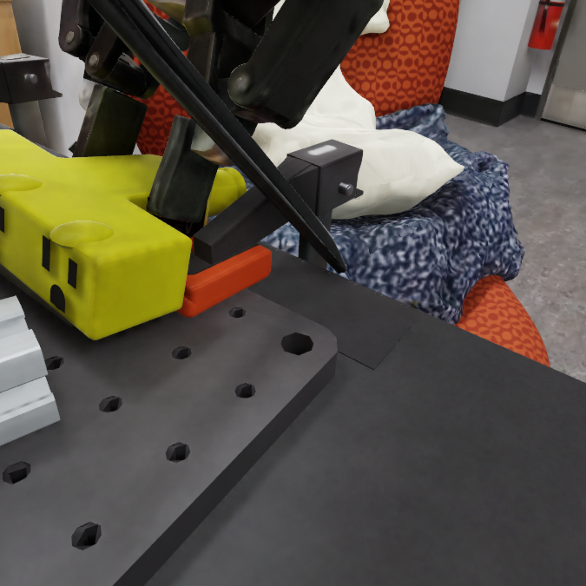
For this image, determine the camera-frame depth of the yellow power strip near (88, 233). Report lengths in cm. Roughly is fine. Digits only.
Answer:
14
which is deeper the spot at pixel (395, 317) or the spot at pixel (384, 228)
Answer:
spot at pixel (384, 228)
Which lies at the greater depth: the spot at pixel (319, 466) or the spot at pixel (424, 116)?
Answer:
spot at pixel (424, 116)
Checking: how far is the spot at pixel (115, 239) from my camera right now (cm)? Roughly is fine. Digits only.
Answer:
15
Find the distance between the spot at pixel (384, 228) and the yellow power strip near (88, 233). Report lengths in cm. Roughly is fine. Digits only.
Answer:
44
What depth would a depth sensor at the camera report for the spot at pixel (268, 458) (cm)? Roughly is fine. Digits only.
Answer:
15
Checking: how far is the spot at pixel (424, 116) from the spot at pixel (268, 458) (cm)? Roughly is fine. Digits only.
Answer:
67
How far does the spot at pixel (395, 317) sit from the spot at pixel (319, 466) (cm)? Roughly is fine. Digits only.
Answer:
7
